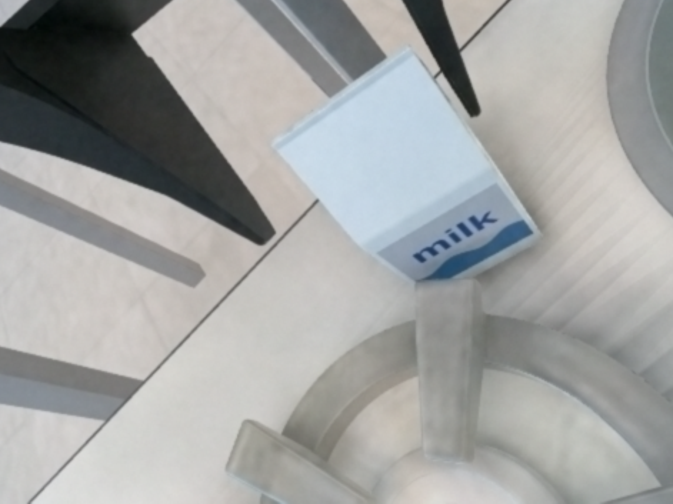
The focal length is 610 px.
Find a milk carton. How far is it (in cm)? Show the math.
Pixel: (393, 159)
Edges: (347, 232), (477, 139)
Span in pixels = √((477 - 347)² + (232 - 139)²) = 160 px
True span ≈ 3.9 cm
Distance = focal length · true span / span in pixels = 610 · 3.9 / 160 = 14.9 cm
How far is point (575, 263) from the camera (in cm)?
17.6
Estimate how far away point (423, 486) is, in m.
0.163
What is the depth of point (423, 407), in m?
0.160
